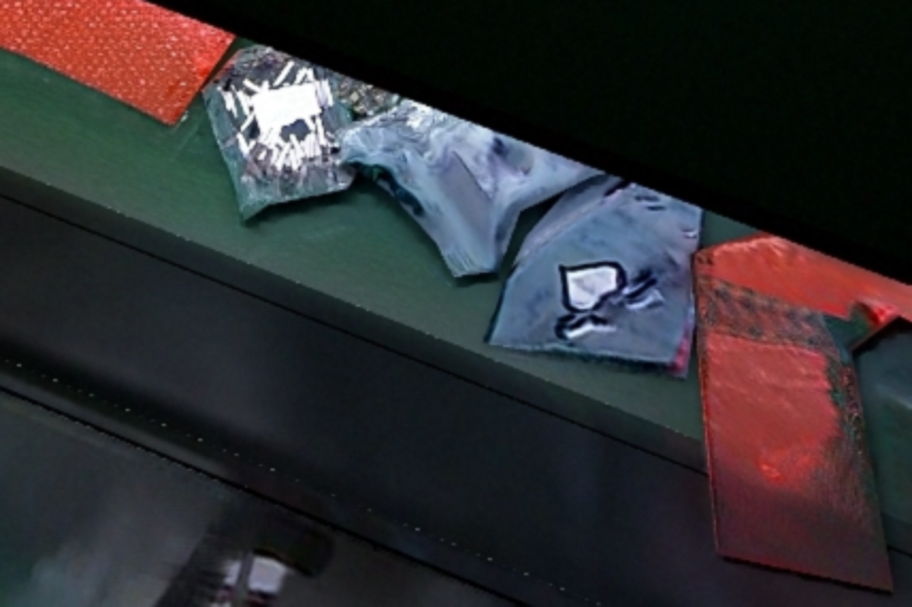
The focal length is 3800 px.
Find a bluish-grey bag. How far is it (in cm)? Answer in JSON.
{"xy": [627, 275], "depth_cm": 400.6}
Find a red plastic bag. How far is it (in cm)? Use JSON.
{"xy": [772, 337], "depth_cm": 394.3}
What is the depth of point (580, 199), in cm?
407.2
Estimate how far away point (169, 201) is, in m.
4.11
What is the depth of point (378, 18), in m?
3.14
